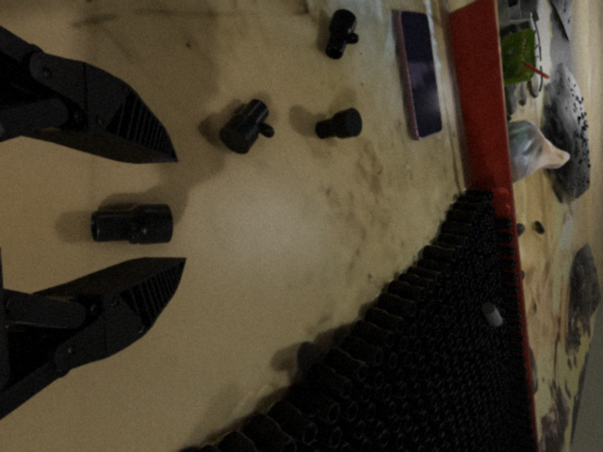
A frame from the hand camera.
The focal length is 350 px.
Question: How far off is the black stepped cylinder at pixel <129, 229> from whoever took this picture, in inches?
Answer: ~7.9 in

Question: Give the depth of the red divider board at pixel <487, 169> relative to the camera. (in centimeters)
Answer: ~61.5 cm

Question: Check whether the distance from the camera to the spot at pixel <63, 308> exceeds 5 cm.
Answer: Yes

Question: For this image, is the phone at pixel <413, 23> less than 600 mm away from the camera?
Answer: Yes

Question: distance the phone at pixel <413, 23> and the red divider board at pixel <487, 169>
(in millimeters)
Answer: ~293 mm

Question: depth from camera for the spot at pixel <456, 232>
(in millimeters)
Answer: ~543 mm

